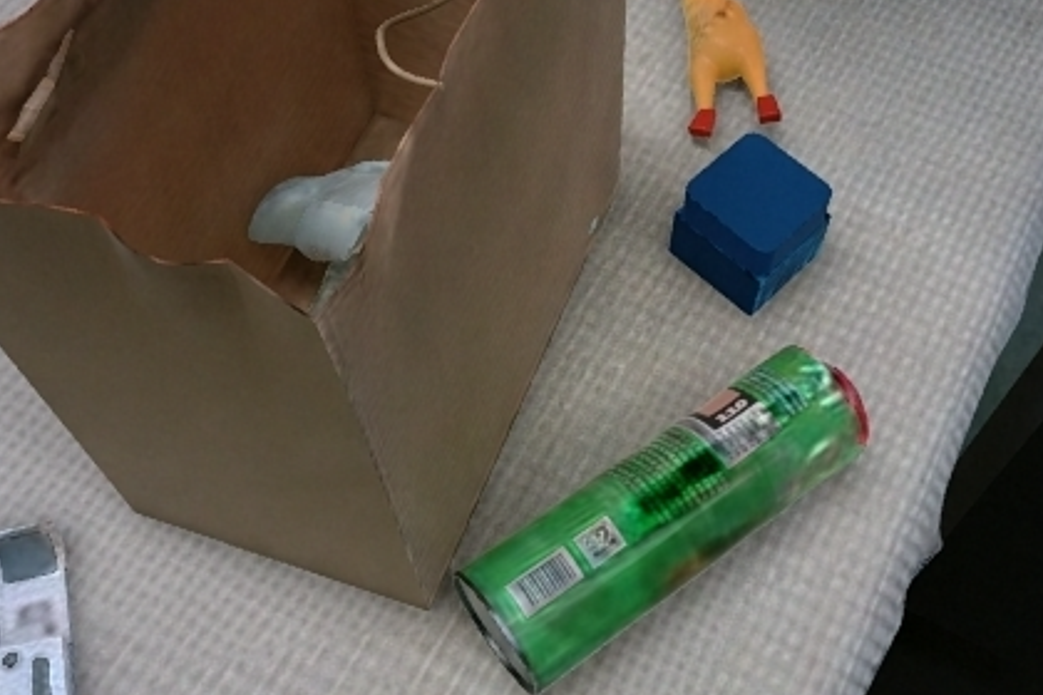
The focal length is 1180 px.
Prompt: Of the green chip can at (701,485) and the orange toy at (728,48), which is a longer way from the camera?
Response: the orange toy

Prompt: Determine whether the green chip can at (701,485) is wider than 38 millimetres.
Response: yes

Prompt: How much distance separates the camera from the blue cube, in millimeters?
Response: 622 millimetres

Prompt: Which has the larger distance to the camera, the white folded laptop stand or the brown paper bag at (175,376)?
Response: the white folded laptop stand

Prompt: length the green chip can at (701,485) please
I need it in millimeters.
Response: 206 millimetres

